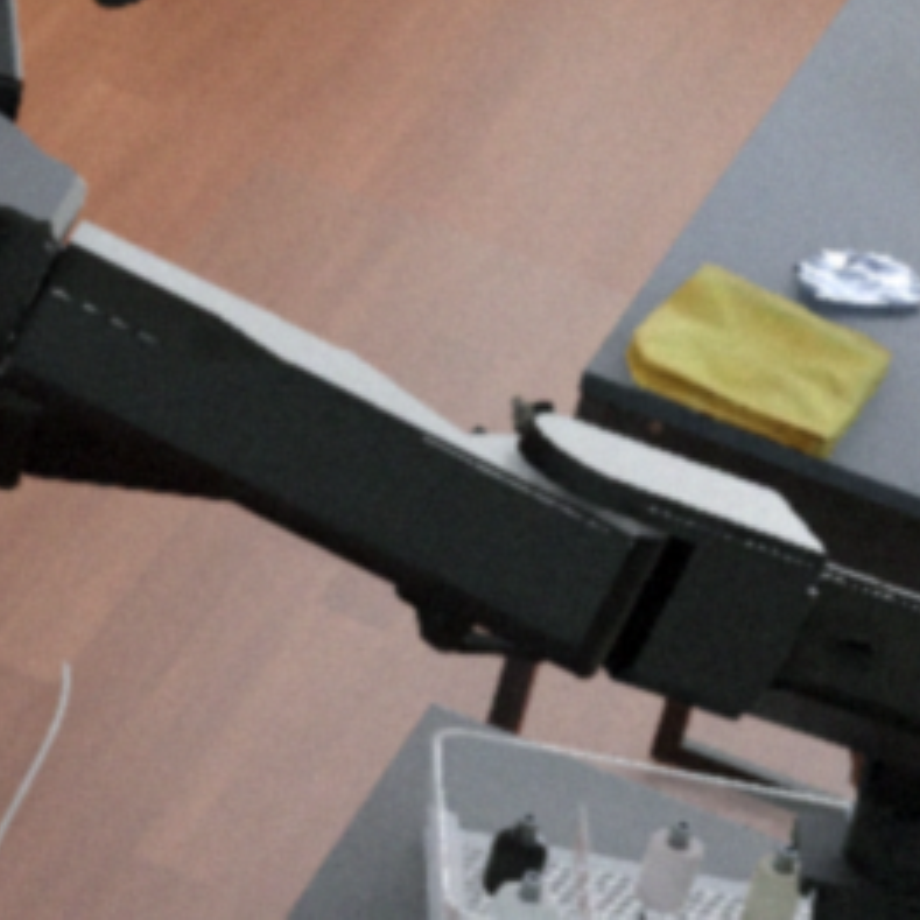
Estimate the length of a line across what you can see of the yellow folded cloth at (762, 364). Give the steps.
Physical span ≈ 14.8 cm
Edges: (651, 313), (860, 410)
Span in the image = √((860 − 651)² + (410 − 313)²) = 230 px
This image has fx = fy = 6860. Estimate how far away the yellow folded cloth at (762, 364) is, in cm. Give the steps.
Distance = focal length × physical span / span in the image = 6860 × 14.8 / 230 = 441.4 cm
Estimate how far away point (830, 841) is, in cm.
368.2
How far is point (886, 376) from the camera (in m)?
4.391
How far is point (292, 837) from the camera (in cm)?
511.9
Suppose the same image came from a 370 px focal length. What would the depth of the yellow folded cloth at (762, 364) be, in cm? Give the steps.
Distance = focal length × physical span / span in the image = 370 × 14.8 / 230 = 23.8 cm
